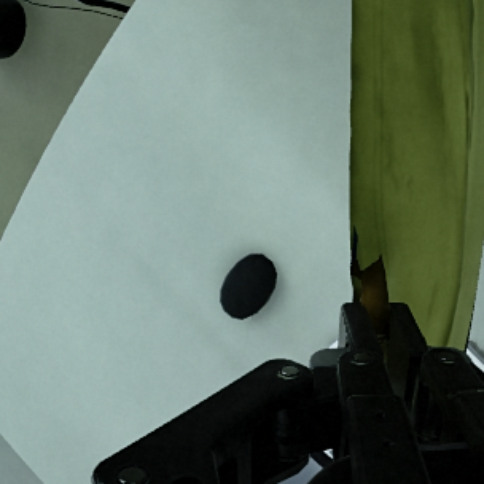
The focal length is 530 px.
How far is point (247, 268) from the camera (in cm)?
59.7
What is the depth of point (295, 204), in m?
0.577
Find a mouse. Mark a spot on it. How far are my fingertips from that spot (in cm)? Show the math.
Where the fingertips would meet: at (370, 329), depth ~ 17.2 cm
Mouse: at (250, 293), depth ~ 59.9 cm
Ahead = object depth - fingertip depth = 59.9 - 17.2 = 42.7 cm
Right of the fingertips ~ -6.2 cm
Down from the fingertips ~ 0.7 cm
Distance = sqrt(ahead**2 + right**2 + down**2) = sqrt(42.7**2 + (-6.2)**2 + 0.7**2) = 43.2 cm
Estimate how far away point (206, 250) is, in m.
0.640
